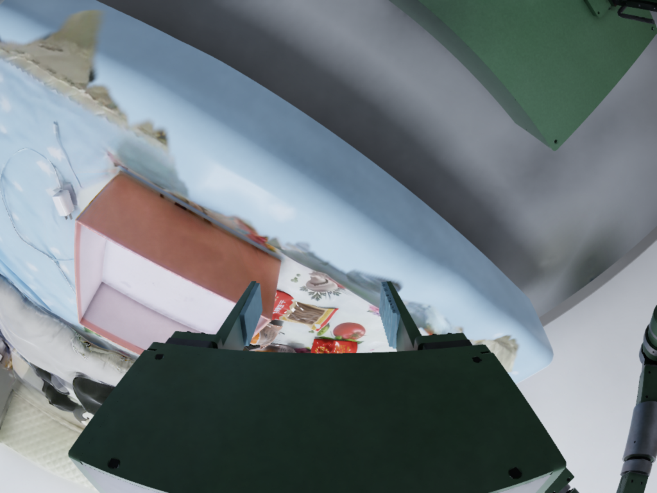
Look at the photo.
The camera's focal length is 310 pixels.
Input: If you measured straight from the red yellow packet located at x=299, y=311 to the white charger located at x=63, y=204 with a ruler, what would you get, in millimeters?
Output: 462mm
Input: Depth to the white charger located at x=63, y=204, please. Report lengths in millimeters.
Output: 366mm
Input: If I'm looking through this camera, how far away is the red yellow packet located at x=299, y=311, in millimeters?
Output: 548mm
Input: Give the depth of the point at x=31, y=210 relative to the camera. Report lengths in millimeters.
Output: 398mm
